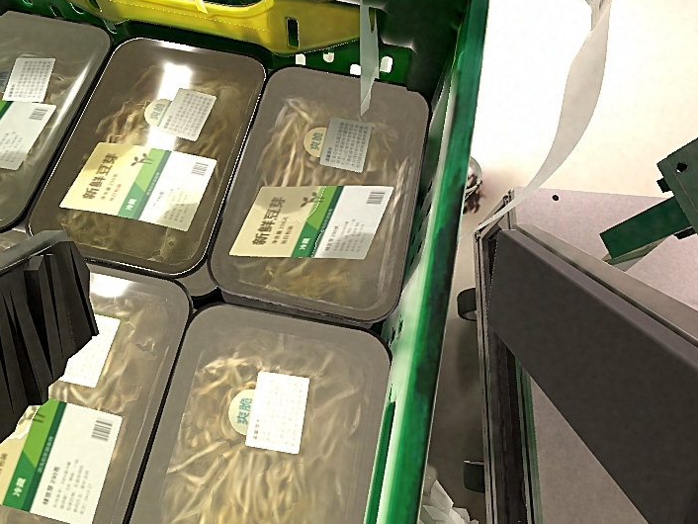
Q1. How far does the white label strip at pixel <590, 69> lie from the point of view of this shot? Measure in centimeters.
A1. About 28.5 centimeters.

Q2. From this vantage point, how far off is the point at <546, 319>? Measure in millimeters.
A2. About 69 millimeters.

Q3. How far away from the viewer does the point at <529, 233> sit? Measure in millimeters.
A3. About 80 millimeters.

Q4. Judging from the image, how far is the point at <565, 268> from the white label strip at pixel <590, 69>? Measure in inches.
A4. About 10.9 inches.

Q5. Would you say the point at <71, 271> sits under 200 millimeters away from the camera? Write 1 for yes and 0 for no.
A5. 1

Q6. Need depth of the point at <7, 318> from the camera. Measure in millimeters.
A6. About 58 millimeters.

